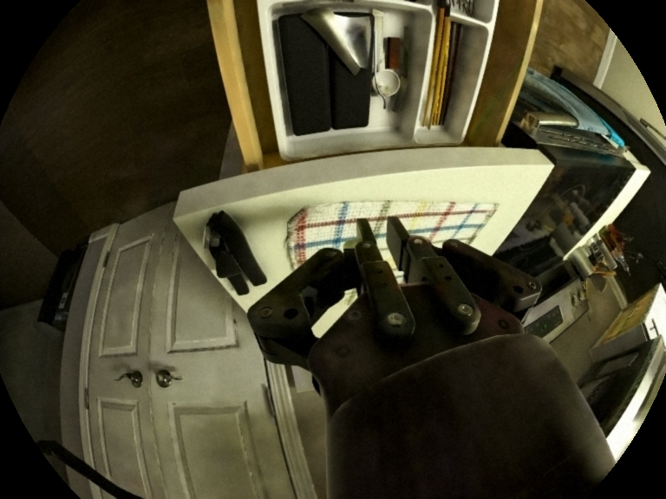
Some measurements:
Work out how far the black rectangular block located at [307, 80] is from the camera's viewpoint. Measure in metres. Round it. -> 0.23
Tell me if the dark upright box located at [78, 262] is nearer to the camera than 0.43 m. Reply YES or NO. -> NO.
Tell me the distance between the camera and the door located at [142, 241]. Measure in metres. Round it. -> 1.00
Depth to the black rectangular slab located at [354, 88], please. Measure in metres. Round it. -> 0.26
